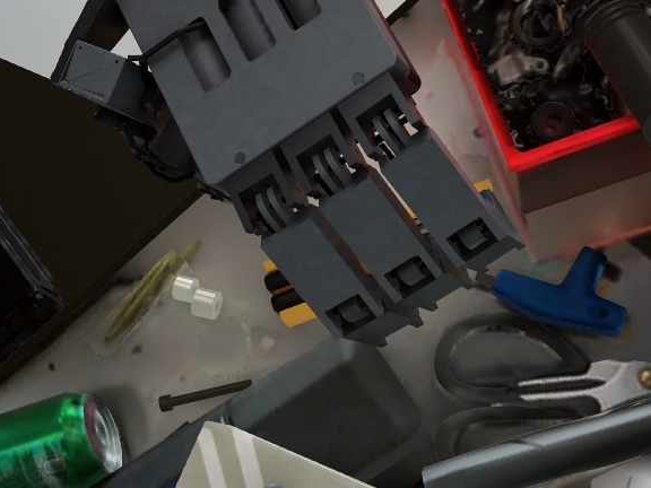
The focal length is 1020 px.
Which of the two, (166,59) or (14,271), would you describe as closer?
(166,59)

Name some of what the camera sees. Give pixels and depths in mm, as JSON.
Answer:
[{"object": "long silver-grey bar", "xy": [484, 467], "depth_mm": 493}, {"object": "red parts tray", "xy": [616, 156], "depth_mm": 555}, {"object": "grey handled scissors", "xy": [547, 400], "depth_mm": 587}]

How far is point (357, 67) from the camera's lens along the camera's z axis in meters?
0.428

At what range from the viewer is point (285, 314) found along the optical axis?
0.616 m

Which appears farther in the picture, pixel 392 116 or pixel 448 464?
pixel 448 464

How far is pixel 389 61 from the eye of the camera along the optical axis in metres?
0.423

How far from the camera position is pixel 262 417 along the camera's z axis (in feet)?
1.827

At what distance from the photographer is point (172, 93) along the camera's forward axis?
0.460 m

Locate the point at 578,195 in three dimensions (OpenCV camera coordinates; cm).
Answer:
(15.7, -3.0, 62.6)

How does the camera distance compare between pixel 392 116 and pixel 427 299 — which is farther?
pixel 427 299

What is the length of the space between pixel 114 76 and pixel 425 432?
0.876 ft

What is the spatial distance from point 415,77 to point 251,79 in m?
0.072

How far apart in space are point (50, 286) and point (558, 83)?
32.61 inches

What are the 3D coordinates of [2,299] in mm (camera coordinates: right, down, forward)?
(-354, 61, 1128)

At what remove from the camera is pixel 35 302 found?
46.31 inches

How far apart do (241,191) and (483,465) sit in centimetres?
18.1

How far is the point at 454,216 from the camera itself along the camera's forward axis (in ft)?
1.450

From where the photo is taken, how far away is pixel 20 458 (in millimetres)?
575
